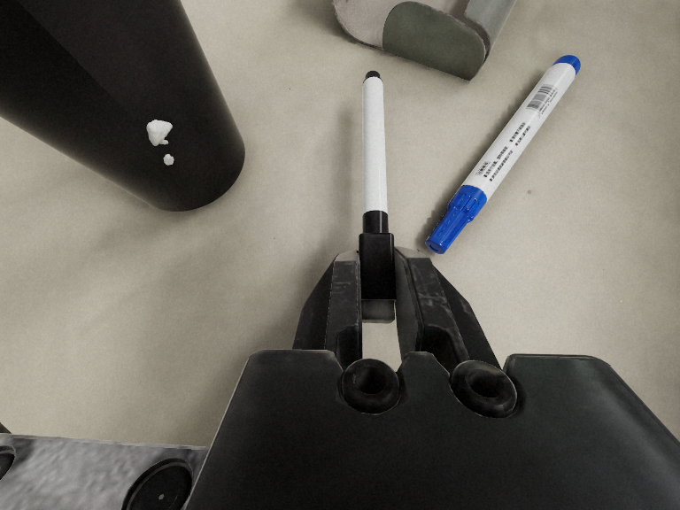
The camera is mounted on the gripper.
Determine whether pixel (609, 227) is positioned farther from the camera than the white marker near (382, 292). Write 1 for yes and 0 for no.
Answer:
1
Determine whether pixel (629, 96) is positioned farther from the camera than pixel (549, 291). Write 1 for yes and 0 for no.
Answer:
1
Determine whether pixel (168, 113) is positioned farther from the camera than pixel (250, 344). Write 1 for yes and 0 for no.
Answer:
0
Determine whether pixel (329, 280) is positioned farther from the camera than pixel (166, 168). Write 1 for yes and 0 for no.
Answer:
0
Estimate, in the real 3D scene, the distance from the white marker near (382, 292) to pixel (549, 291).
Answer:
Around 3.2 inches
